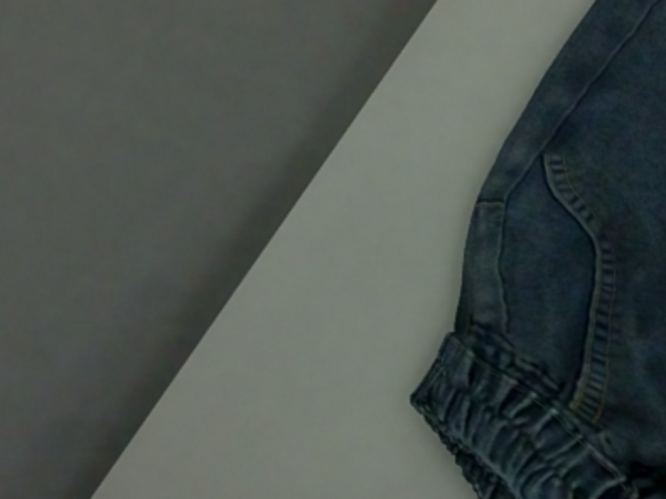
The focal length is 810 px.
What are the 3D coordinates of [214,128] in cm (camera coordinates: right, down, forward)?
(-4.9, -5.8, 43.1)

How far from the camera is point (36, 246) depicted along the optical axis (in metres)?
0.415

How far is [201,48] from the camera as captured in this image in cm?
40.0

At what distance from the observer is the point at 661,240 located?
0.286m

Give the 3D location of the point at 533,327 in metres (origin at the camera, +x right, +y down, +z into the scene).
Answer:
(0.080, 0.031, 0.310)

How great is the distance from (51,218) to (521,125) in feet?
0.704

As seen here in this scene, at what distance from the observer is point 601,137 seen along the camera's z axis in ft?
0.997

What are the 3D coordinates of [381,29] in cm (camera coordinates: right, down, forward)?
(3.2, -11.8, 45.3)

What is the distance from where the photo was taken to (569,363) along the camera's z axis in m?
0.297

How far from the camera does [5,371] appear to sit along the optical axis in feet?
1.472

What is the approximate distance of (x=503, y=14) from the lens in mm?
363

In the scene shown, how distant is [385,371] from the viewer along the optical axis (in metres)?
0.376

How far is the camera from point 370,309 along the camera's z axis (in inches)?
15.23
